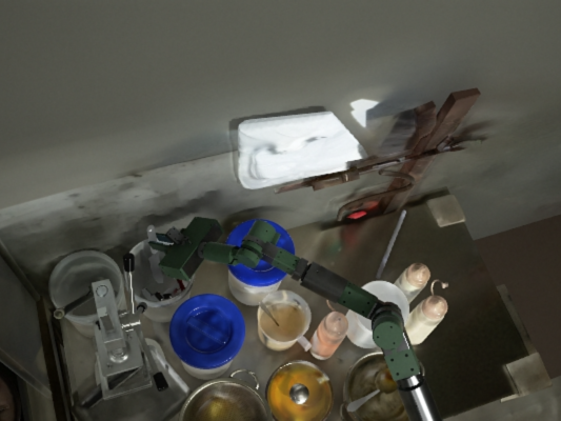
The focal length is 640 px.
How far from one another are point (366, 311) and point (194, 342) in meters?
0.431

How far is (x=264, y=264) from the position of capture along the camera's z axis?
162.9 centimetres

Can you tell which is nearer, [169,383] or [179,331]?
[179,331]

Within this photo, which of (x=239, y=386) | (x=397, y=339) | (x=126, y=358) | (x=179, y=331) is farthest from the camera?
(x=239, y=386)

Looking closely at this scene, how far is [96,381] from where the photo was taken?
1.671 meters

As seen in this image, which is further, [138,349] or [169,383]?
[169,383]

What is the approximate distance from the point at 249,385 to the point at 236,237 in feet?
1.225

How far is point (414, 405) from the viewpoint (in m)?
1.338

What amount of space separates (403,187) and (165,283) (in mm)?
730

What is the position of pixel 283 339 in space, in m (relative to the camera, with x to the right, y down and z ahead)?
(0.009, 0.345, 1.703)

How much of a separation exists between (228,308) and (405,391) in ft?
1.527

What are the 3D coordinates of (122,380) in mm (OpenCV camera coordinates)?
(-411, 443, 1672)

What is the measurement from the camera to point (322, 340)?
1620mm

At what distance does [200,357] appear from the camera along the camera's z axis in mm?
1491

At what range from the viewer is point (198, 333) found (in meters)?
1.535

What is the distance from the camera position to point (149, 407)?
65.13 inches

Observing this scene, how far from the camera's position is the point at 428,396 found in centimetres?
134.3

